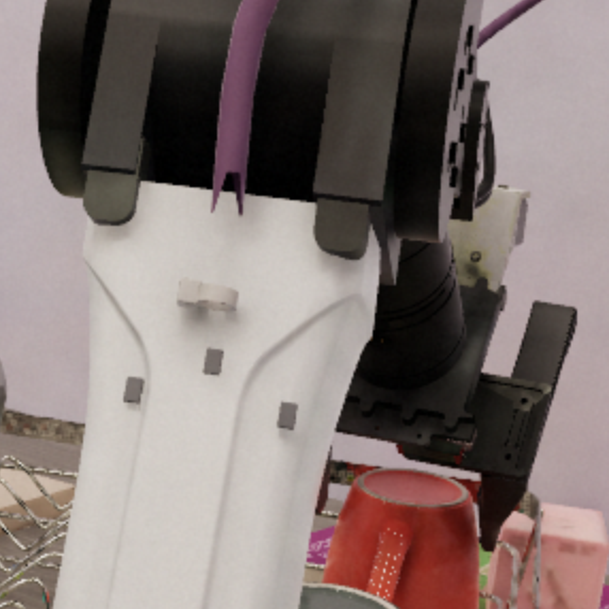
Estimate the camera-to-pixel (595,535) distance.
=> 87.7 cm
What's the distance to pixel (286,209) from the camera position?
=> 33.2 cm
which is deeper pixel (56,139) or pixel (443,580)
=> pixel (443,580)
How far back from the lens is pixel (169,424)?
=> 32.2 cm
